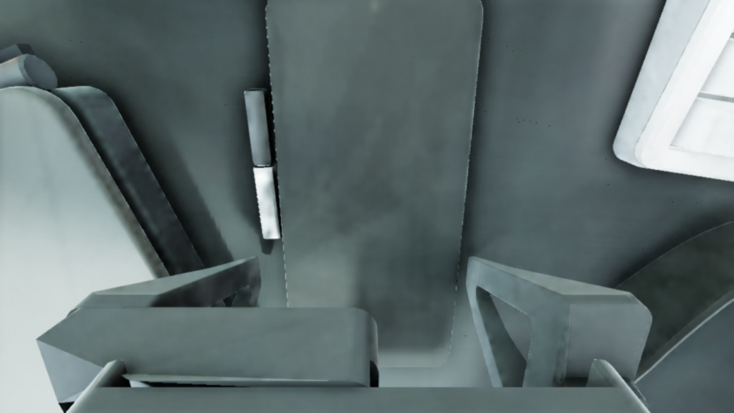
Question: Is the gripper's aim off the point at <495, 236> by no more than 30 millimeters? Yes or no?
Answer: No.

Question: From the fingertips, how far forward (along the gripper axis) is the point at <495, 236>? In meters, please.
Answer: 0.011 meters.

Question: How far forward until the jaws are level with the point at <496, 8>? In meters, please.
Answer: 0.012 meters.

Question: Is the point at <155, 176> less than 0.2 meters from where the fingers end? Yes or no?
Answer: Yes.

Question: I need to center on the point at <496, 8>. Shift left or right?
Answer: Right.

